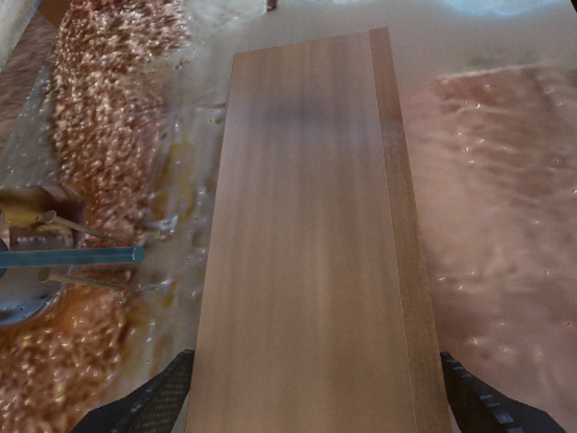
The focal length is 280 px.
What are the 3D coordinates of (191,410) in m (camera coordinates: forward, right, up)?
(0.094, -0.031, -0.062)

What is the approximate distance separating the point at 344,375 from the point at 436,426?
0.028 m

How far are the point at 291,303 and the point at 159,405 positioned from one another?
4.5 centimetres

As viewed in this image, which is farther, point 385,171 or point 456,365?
point 385,171

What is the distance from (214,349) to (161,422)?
24 mm

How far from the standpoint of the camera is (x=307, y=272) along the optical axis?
0.331 ft

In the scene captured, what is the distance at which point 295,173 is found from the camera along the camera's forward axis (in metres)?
0.117

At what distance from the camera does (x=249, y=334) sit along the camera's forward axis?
9.8 cm

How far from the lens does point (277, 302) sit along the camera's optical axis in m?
0.100

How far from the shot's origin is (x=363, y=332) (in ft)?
0.293

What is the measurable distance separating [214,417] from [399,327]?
0.213 ft

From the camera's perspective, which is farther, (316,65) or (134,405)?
(316,65)

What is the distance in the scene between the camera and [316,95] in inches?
5.11

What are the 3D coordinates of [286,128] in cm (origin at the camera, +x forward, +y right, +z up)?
(12.7, 0.0, 4.0)

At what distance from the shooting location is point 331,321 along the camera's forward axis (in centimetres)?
9.3

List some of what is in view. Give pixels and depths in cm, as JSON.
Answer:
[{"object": "light brown wood plank", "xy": [281, 301], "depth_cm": 9.9}]

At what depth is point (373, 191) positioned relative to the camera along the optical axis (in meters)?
0.106

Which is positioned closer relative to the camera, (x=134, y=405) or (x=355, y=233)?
(x=134, y=405)
